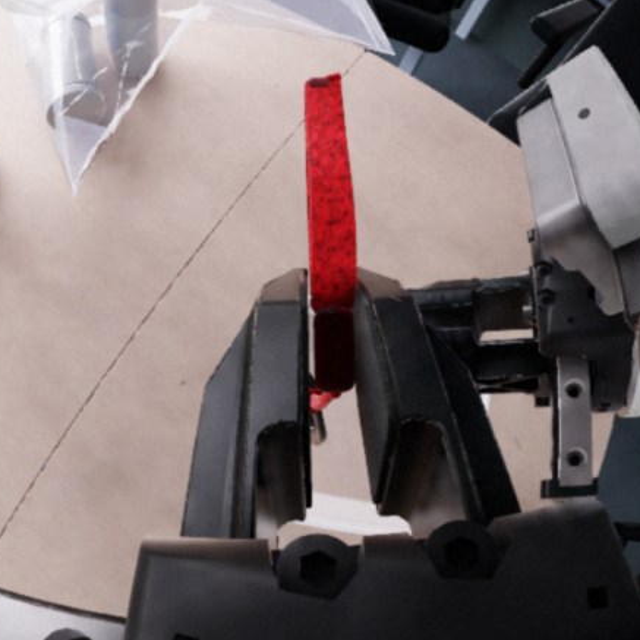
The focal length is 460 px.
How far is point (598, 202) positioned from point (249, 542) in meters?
0.073

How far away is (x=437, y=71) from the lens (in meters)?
1.541

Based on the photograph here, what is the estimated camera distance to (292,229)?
329 millimetres

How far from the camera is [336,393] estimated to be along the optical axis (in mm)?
95

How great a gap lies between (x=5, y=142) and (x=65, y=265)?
0.132 m

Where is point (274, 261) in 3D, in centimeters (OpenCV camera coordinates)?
(-3.2, -4.1, 31.9)

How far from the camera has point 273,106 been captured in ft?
1.169

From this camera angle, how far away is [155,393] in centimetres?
27.6

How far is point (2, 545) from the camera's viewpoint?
22.2cm

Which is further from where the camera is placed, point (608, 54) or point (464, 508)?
point (608, 54)

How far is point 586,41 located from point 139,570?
0.768 m

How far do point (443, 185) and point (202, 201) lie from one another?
204 millimetres

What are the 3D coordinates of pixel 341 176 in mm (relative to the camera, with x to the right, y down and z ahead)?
(4, -28, 85)

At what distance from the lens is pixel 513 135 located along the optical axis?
2.648 ft

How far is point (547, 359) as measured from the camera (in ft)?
0.436

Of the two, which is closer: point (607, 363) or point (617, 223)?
point (617, 223)

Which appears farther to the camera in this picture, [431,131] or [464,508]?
[431,131]
